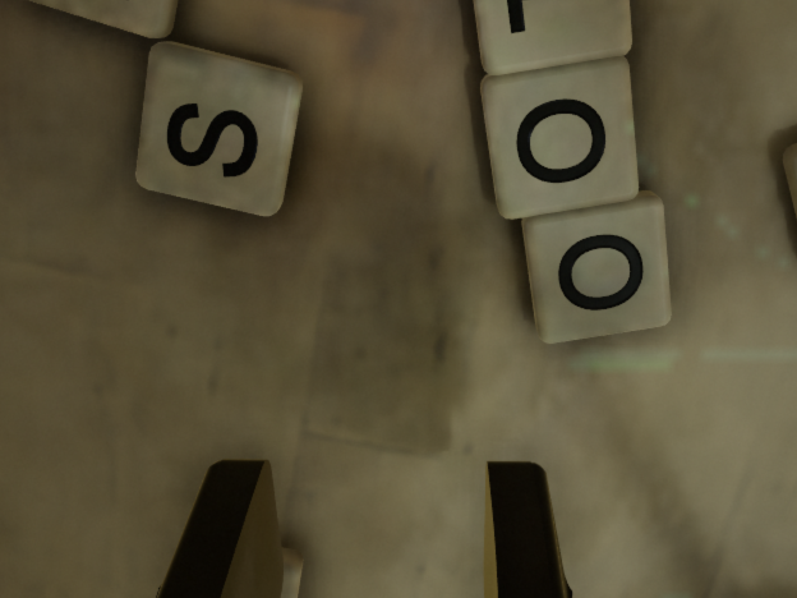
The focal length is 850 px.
required lateral move for the point at 724,332: Right
the point at 724,332 offset from the fingertips along pointing direction: 24 mm
